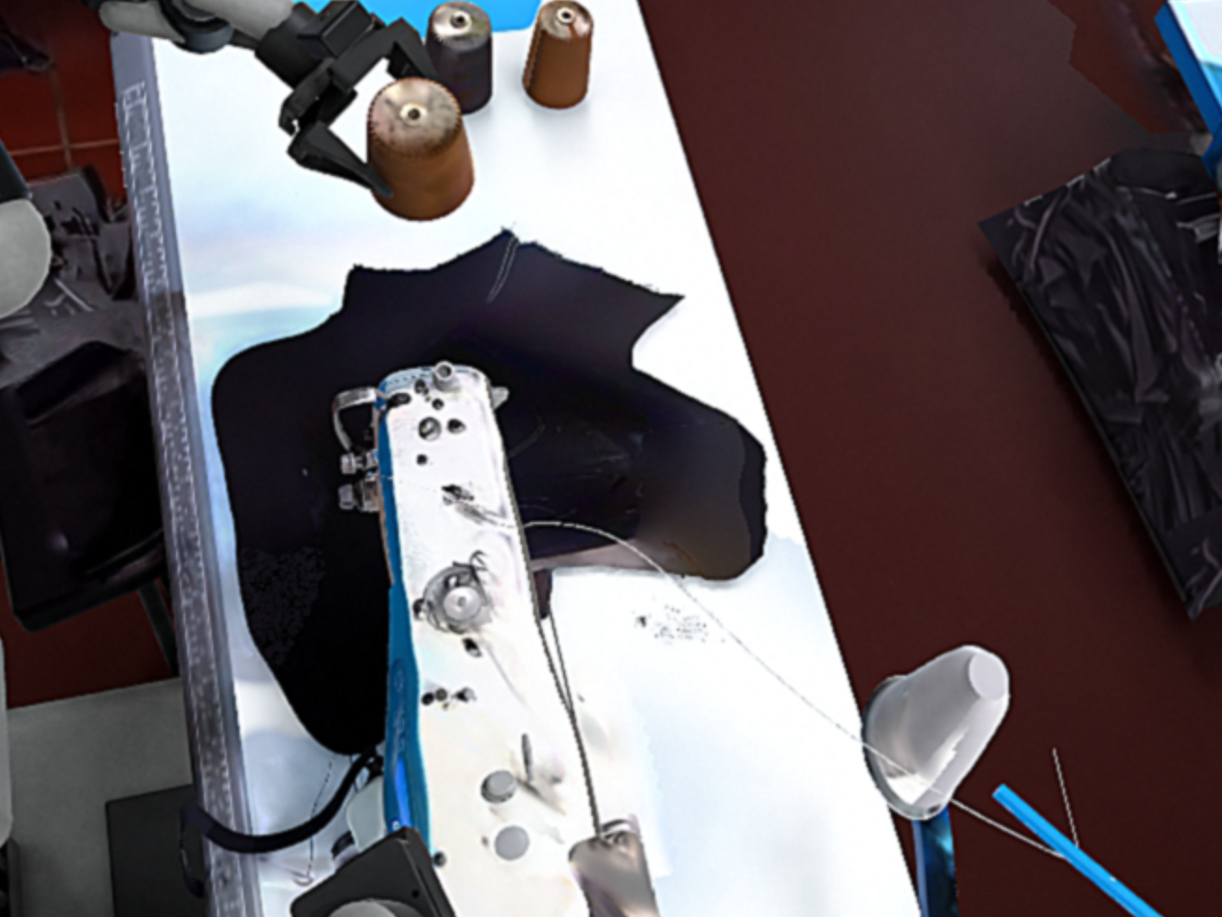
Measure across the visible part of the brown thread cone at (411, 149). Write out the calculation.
True size ≈ 7.7 cm
Endpoints: (367, 155), (469, 143)
Size in pixels = √((469 − 367)² + (155 − 143)²) = 103 px
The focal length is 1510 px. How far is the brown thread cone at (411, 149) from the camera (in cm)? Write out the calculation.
Distance = focal length × true size ÷ size in pixels = 1510 × 7.7 ÷ 103 = 112.9 cm
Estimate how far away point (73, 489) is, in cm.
134.7
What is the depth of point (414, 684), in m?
1.030
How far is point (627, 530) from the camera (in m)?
1.338
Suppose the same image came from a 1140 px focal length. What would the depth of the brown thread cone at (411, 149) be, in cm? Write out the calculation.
Distance = focal length × true size ÷ size in pixels = 1140 × 7.7 ÷ 103 = 85.2 cm
